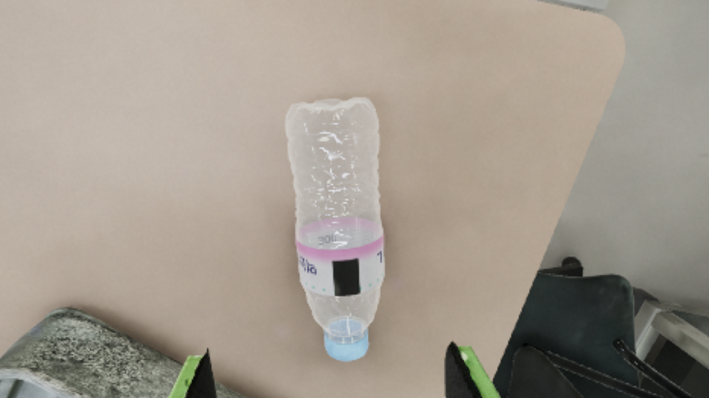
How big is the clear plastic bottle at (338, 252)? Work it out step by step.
Real size ≈ 15.3 cm
Edge pixels: (330, 98), (344, 343)
Apparent size = √((344 - 330)² + (343 - 98)²) = 245 px
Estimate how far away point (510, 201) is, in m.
0.271
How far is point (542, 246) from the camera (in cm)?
28.2
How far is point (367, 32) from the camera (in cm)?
23.7
